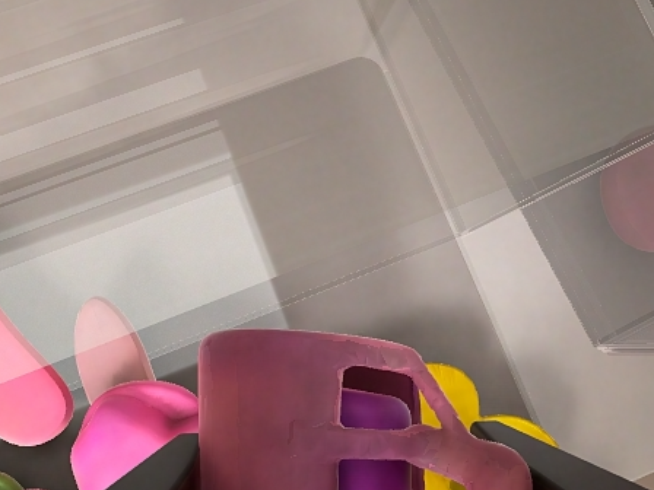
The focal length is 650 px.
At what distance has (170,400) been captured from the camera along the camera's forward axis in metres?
0.171

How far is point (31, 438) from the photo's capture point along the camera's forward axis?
17.9 cm

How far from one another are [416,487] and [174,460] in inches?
1.55

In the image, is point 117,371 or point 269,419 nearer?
point 269,419

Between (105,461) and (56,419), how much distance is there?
29 millimetres

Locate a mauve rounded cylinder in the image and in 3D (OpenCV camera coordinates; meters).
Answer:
(285,464), at (-0.005, 0.028, 0.082)

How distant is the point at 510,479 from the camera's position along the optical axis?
8.1cm

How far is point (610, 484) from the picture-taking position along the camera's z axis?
79 millimetres

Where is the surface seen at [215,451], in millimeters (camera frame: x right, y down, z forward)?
(-15, 29, 89)

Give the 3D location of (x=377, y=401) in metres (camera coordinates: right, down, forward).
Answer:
(0.007, 0.022, 0.093)

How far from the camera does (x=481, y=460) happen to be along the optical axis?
0.083 m

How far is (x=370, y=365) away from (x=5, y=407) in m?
0.136

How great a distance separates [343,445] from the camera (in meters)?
0.083

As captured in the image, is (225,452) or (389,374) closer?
(225,452)

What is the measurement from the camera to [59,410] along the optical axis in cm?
18.1

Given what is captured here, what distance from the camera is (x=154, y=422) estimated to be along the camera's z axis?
0.166 m

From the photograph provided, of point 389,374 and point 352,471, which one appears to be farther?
point 389,374

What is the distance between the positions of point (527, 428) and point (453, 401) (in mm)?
24
